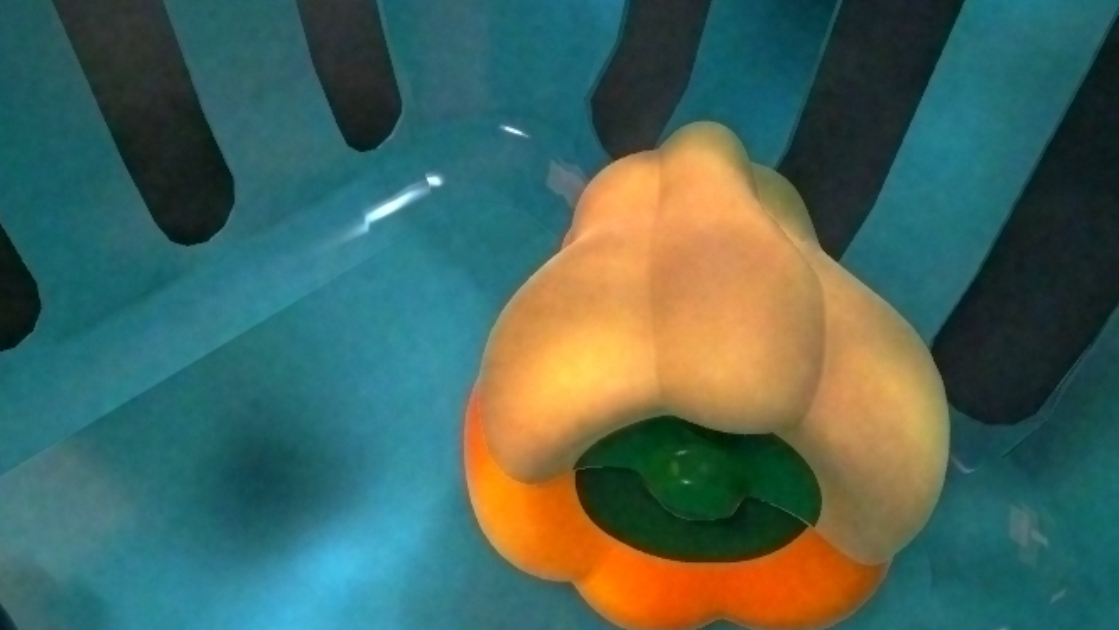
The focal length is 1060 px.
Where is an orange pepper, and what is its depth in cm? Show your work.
Position in the image: (708, 343)
Opposite edges: (526, 282), (907, 542)
Apparent span = √((907 − 526)² + (542 − 282)²) = 461 px
Real span ≈ 4.4 cm
Distance from the camera = focal length × real span / apparent span = 1060 × 4.4 / 461 = 10.1 cm
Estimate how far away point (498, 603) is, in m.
0.130
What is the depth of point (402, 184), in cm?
17.4
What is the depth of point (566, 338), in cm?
9.9
